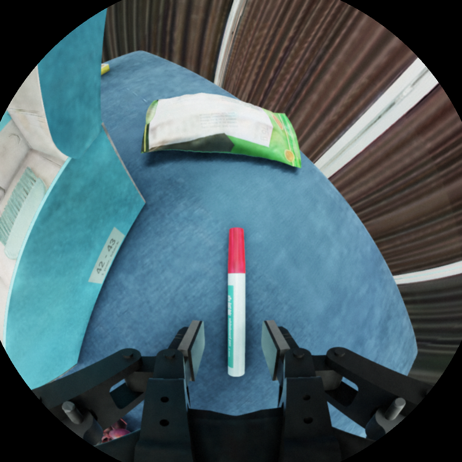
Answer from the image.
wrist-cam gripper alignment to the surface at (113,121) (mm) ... 173 left, 232 up
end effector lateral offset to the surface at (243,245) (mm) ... 10 right
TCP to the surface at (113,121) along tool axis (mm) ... 74
